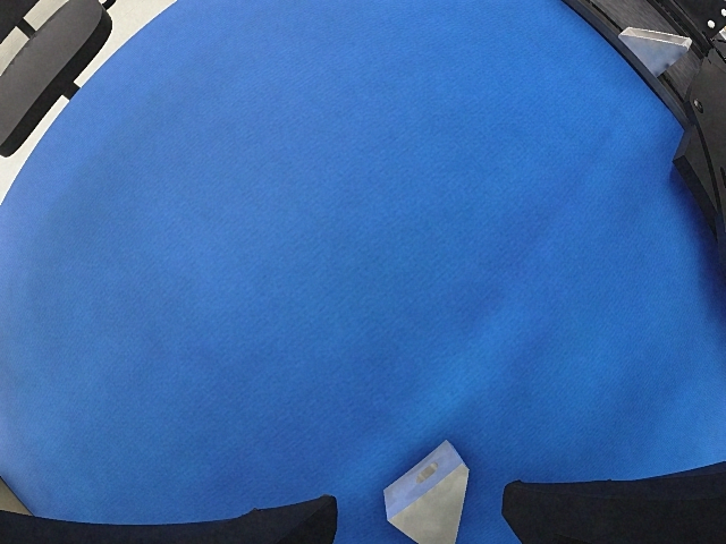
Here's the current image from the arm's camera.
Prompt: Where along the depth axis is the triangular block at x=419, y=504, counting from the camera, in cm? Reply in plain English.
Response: The depth of the triangular block at x=419, y=504 is 7.7 centimetres.

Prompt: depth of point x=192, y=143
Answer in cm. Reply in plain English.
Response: Along the camera's viewing axis, point x=192, y=143 is 10.8 centimetres out.

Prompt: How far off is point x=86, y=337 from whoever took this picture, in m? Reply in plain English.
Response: From the viewpoint of this photo, point x=86, y=337 is 0.099 metres away.

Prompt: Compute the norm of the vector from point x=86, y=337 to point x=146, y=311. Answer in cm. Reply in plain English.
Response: Measured in 3D, the distance from point x=86, y=337 to point x=146, y=311 is 3.7 centimetres.

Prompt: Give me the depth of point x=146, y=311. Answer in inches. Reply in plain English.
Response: In this image, the depth of point x=146, y=311 is roughly 4.0 inches.

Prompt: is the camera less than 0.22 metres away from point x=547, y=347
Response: Yes

